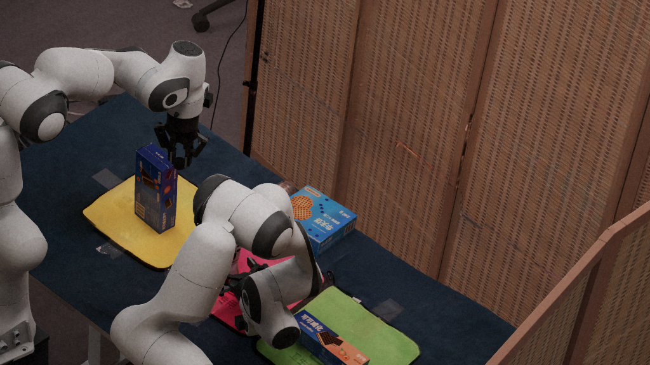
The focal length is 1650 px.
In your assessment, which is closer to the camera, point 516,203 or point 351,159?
point 516,203

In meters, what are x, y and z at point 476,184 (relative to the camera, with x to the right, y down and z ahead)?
(0.410, 0.004, 4.461)

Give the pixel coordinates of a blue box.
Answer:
(153, 185)

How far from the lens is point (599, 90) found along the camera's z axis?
3.96 m

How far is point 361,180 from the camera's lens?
4938mm

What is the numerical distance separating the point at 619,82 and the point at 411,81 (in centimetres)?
79.0

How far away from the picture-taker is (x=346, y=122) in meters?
4.88

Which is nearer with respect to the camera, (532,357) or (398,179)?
(532,357)

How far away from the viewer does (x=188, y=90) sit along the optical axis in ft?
12.17

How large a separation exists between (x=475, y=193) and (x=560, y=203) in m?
0.32

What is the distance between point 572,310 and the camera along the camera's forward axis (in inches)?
112.19

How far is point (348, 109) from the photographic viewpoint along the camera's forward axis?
15.907ft

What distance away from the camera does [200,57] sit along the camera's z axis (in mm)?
3705

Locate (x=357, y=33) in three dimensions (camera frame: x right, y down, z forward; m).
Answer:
(0.091, -0.423, 4.666)

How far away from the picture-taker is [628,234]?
284.0 cm

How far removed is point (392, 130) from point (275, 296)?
1173 millimetres

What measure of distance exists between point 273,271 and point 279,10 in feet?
4.79

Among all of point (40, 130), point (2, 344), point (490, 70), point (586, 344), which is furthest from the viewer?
point (490, 70)
